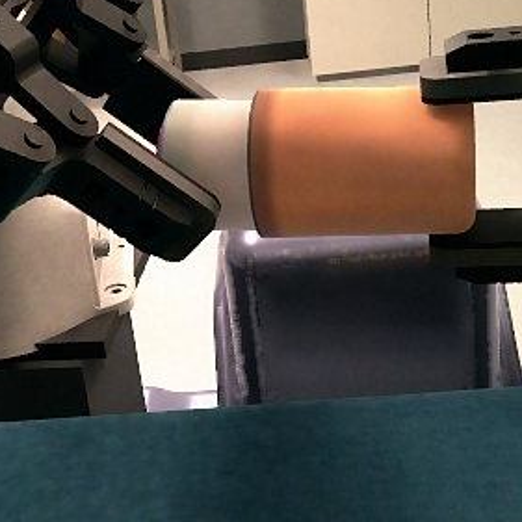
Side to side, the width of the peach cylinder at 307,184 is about 0.038 m.
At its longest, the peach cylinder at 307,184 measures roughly 0.055 m.
